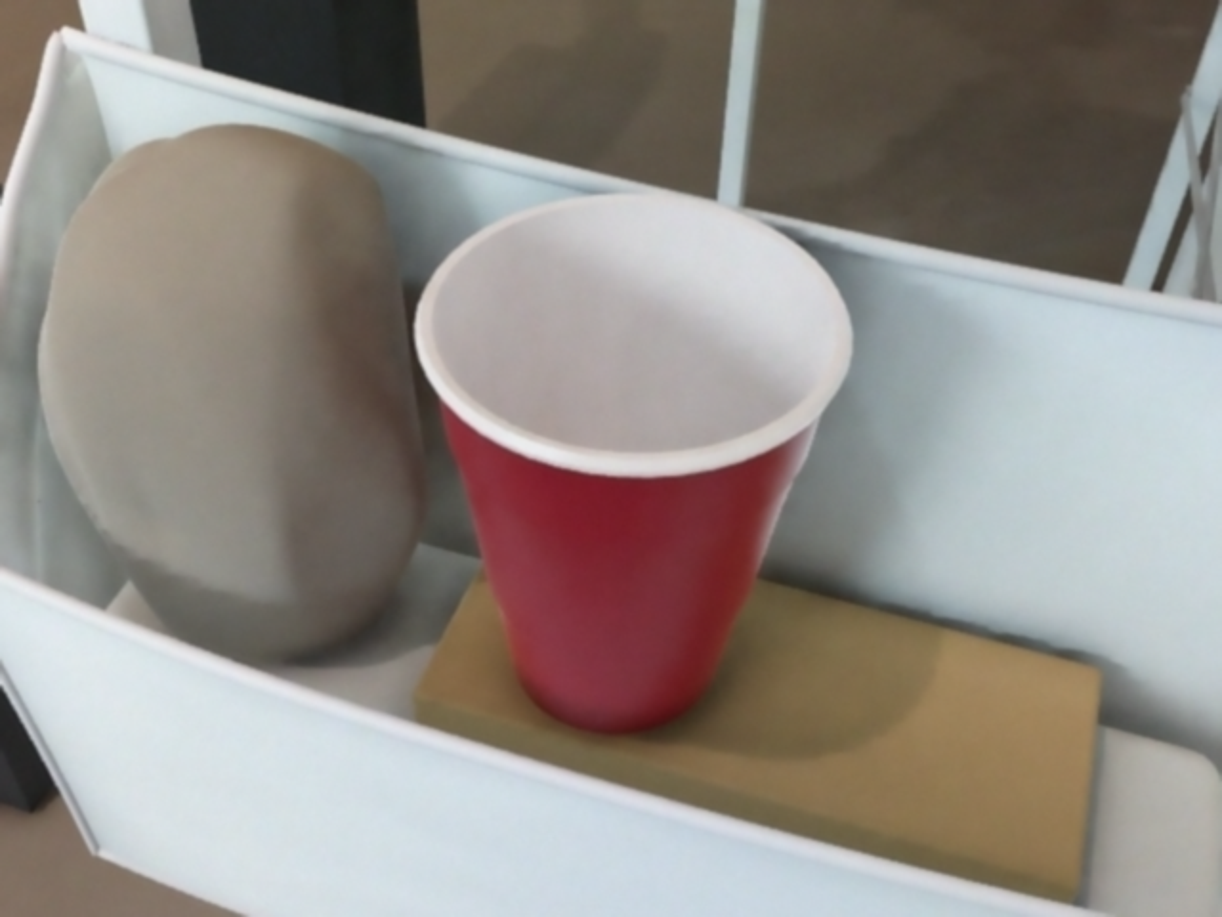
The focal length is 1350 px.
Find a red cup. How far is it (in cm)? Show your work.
Location: (690, 319)
Edges: (591, 196), (727, 643)
Size in the image = √((727 - 591)² + (643 - 196)²) = 467 px
Actual size ≈ 11.3 cm
Distance = focal length × actual size / size in the image = 1350 × 11.3 / 467 = 32.7 cm
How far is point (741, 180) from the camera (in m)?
1.206
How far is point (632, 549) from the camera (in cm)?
28.2
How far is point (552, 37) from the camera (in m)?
1.723
